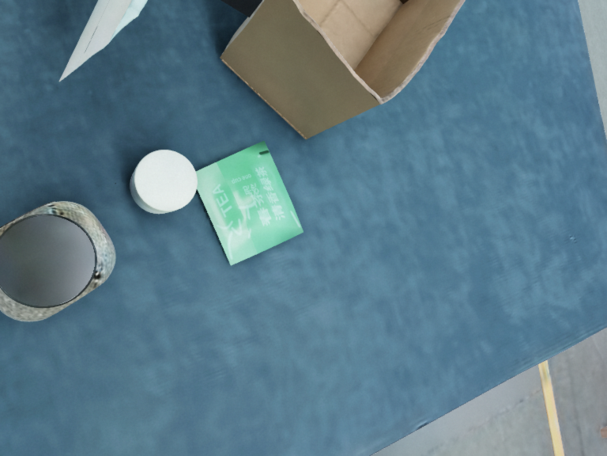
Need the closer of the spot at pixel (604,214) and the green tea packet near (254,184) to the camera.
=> The green tea packet near (254,184)
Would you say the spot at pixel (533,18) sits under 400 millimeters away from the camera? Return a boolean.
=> False
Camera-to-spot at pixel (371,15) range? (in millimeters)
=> 590 millimeters
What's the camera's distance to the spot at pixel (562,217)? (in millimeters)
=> 720 millimeters
